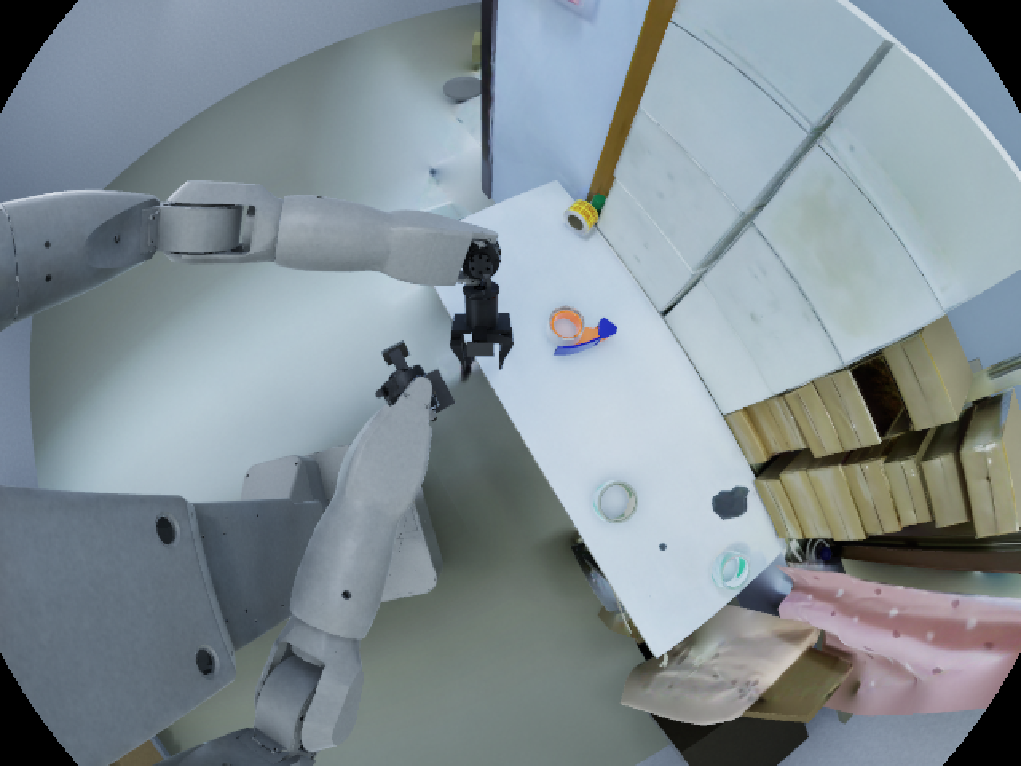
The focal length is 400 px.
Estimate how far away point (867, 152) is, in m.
0.29
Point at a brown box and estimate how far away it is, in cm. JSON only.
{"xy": [838, 393], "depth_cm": 51.9}
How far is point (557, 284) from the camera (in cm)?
94.2
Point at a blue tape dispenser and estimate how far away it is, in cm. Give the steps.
Position in the image: (610, 329)
Opposite edges: (561, 355), (612, 323)
Apparent size = sqrt((612 - 561)^2 + (355 - 323)^2) = 60 px
Real size: about 13.9 cm
Distance from the camera = focal length * real size / apparent size = 400 * 13.9 / 60 = 92.7 cm
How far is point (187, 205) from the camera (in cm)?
33.6
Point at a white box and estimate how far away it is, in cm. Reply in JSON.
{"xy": [890, 168], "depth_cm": 26.6}
